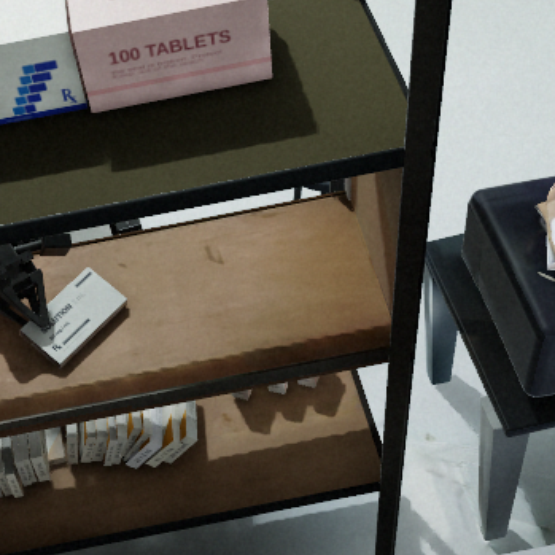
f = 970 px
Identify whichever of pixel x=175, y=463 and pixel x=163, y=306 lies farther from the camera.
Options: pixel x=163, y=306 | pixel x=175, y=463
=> pixel x=175, y=463
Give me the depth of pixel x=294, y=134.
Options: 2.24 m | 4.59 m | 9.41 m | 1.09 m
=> 1.09 m
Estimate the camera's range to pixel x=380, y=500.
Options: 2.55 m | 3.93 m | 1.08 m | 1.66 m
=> 1.66 m
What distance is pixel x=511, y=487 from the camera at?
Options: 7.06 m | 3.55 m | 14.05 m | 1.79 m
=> 1.79 m
